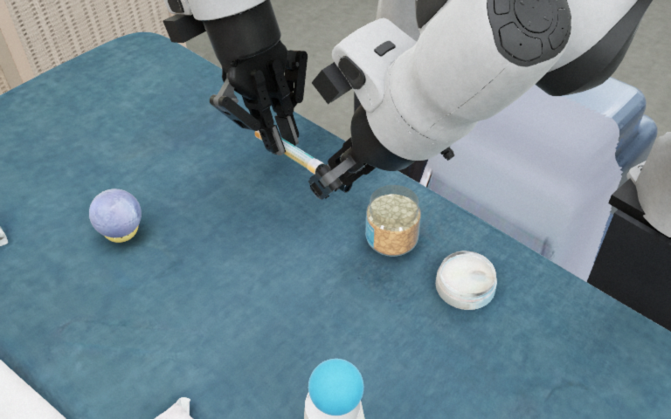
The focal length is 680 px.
Tell me the distance between the clear jar seen at <385, 214> and the blue ball seen at <342, 389>. About 295 millimetres
Confirm or deny: the purple ball seen at <107, 211> is wider than 100 millimetres. Reply YES or NO. NO
Before I do anything, I need to know how wide the blue ball seen at <342, 389> is. About 49 millimetres
Which is the closer of the two, the purple ball seen at <107, 211> or the blue ball seen at <342, 389>? The blue ball
I'm curious how wide the clear jar seen at <385, 214> is. About 66 millimetres
